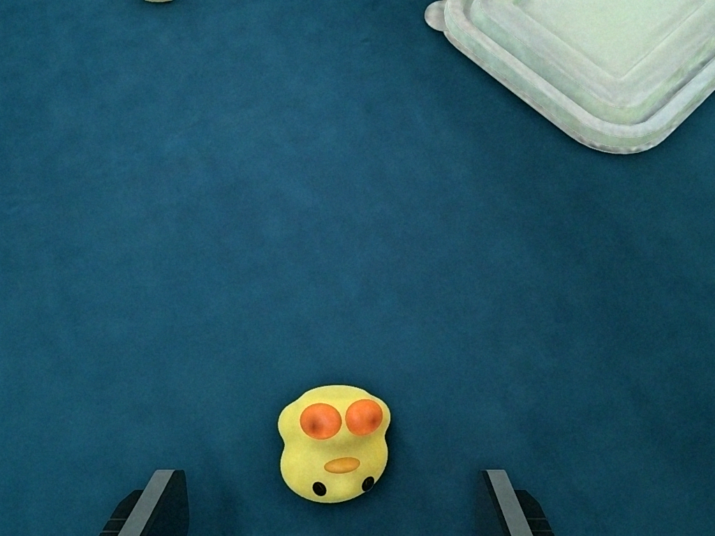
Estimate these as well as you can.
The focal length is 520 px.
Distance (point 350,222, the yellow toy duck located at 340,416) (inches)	3.4
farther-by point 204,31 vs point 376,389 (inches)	2.4
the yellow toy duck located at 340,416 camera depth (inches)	6.2
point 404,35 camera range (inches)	9.9
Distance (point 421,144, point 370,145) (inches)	0.9
